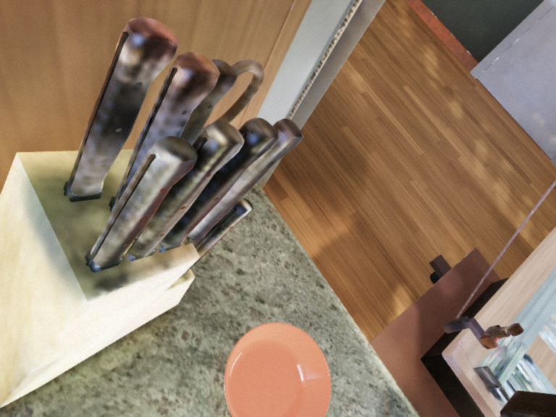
Q1. If you measured straight from the curved handle near <250, 93> to the surface at <87, 156> with a ruler, what would you get?
A1. 128 mm

Q2. For the curved handle near <250, 93> and the surface at <132, 77>, how much farther from the camera is the first?
A2. 110 mm

Q3. Is the surface at <72, 342> located more distant from the camera compared to the knife near <157, 163>?
A3. Yep

Q4. Find out if the surface at <87, 156> is farther than 100 mm from the camera
A4. Yep

Q5. The surface at <229, 228> is how far from the camera?
A5. 273 mm

Q6. I need to know which is nearer the camera, the surface at <34, 342> or the surface at <190, 173>.
A6. The surface at <190, 173>

Q7. For this image, determine the depth of the surface at <38, 221>.
A7. 220 mm

